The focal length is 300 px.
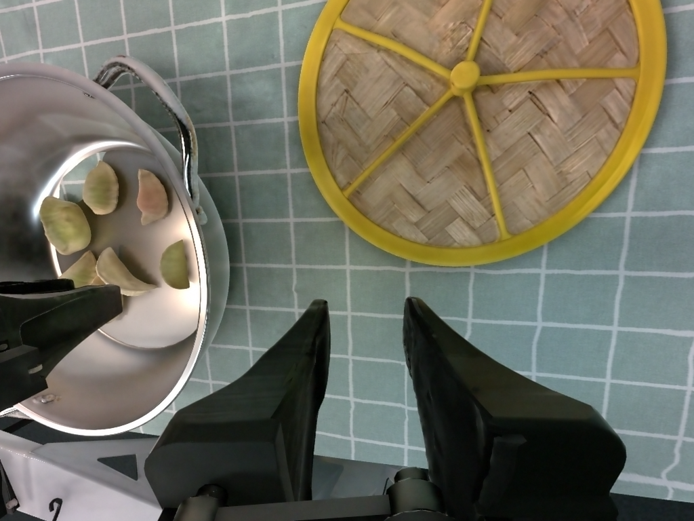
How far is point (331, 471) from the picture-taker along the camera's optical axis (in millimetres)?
475

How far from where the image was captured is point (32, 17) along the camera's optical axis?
0.277 metres

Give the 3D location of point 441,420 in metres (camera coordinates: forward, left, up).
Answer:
(0.068, -0.021, -0.036)

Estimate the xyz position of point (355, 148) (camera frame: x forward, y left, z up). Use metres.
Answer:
(0.209, -0.006, 0.077)

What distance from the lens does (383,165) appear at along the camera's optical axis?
0.204 m

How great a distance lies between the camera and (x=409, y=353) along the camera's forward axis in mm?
104

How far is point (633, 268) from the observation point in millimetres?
204

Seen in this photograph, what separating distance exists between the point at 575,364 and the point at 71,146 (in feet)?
1.517

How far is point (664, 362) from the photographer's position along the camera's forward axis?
0.685 feet

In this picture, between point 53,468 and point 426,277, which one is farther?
point 53,468

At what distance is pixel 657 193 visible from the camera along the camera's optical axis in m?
0.194

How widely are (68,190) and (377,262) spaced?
312 millimetres

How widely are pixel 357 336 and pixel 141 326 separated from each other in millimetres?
222

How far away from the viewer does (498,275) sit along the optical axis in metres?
0.224

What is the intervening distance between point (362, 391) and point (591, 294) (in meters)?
0.188

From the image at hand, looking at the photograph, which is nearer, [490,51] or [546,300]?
[490,51]

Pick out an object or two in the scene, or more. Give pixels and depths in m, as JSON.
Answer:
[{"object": "green dumpling", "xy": [61, 229], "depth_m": 0.281}]
